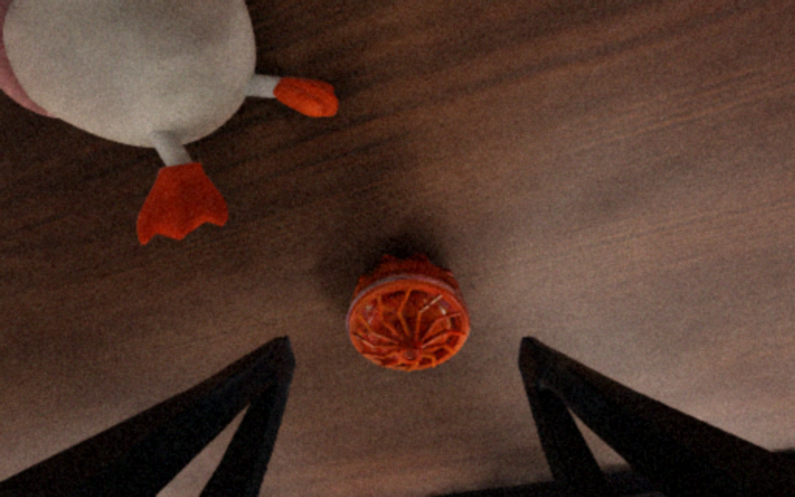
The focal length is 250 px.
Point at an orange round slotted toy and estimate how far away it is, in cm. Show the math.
Position in the image: (421, 297)
Edge pixels: (346, 317), (467, 306)
Apparent span = √((467 − 346)² + (317 − 306)²) = 121 px
Physical span ≈ 4.8 cm
Depth = focal length × physical span ÷ apparent span = 250 × 4.8 ÷ 121 = 9.9 cm
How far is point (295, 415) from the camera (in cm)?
18.0
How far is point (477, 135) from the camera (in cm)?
9.2
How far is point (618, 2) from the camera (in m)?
0.07
